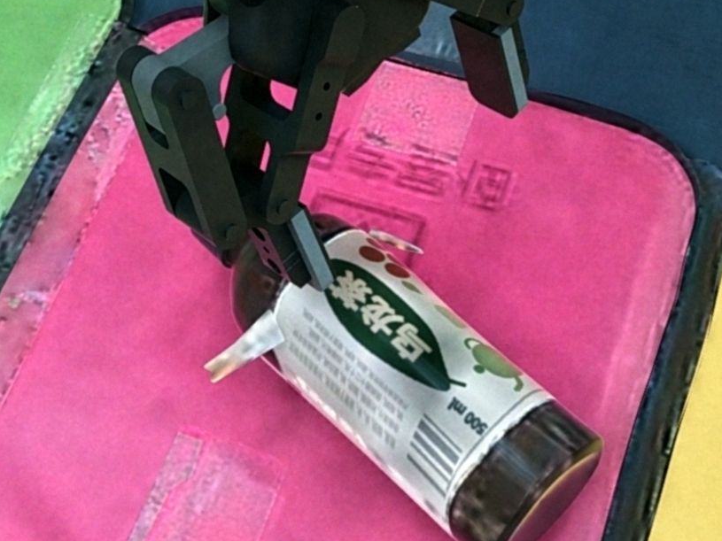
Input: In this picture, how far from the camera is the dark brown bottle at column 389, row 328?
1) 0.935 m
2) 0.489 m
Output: 2) 0.489 m
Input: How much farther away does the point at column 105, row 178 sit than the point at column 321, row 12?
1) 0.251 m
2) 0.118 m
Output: 1) 0.251 m
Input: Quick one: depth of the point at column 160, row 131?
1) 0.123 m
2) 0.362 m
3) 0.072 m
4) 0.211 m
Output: 2) 0.362 m
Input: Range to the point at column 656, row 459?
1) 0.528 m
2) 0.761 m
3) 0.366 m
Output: 1) 0.528 m
